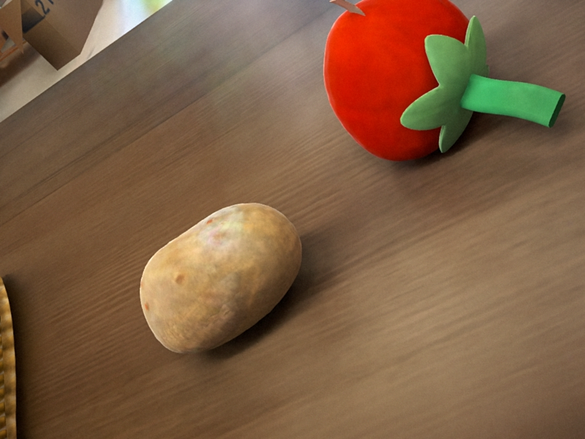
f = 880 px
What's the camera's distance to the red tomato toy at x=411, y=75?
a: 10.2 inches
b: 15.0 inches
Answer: a
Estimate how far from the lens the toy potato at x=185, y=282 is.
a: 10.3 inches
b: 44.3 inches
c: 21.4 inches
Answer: a
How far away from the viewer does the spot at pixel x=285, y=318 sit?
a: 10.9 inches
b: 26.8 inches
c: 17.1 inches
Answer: a
